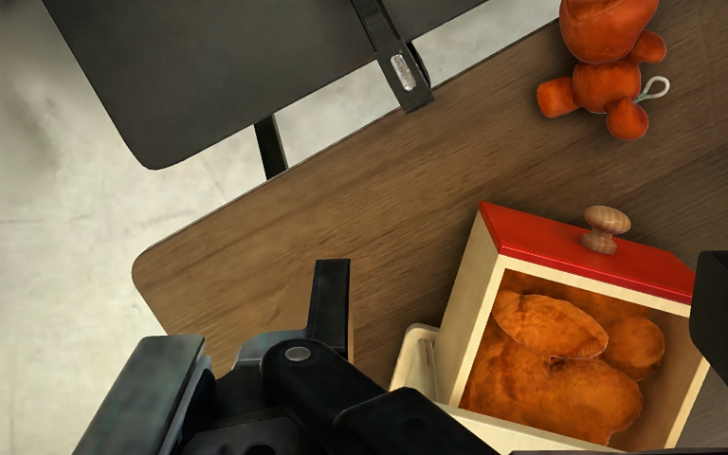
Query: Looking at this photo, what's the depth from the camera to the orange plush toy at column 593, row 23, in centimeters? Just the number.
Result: 37.3
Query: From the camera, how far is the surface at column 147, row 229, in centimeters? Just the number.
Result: 120.5
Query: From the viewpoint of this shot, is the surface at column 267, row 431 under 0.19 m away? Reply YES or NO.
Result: YES
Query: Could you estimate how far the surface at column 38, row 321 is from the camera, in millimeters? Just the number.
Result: 1254
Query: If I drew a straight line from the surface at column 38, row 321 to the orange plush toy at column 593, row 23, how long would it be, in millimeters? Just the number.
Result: 1129
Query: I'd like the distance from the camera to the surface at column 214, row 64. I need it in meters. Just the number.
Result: 0.420
